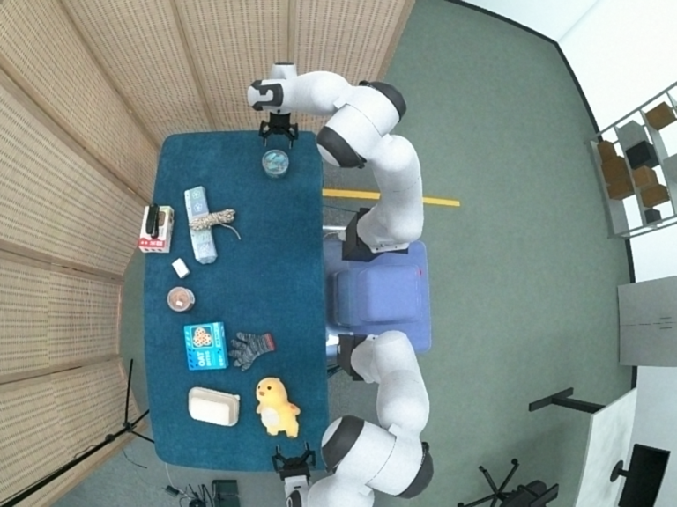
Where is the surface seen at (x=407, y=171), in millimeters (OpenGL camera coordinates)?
(145, 173, -618)

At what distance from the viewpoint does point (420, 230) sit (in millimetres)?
829

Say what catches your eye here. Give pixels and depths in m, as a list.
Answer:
- black stapler [153,224]: 0.978 m
- blue cookie box [212,341]: 0.979 m
- yellow plush toy [273,410]: 0.922 m
- beige lidded food container [226,414]: 0.926 m
- grey glove [260,341]: 1.047 m

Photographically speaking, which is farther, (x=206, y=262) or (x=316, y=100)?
(x=206, y=262)

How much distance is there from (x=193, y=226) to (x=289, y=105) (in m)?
0.605

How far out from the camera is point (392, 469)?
0.419 meters

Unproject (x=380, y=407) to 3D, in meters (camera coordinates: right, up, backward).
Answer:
(0.079, -0.294, -0.529)

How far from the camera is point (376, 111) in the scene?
55.9cm

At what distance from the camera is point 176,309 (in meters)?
0.970

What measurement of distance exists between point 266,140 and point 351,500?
3.660ft

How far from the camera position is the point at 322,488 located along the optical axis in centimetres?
45.6

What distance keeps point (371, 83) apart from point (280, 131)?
557 mm

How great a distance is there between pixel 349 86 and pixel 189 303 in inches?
33.83

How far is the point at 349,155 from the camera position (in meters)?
0.583

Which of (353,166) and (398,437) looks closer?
(398,437)

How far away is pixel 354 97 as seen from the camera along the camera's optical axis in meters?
0.572

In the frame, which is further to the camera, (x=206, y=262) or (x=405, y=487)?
(x=206, y=262)

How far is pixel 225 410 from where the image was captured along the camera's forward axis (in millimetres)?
928
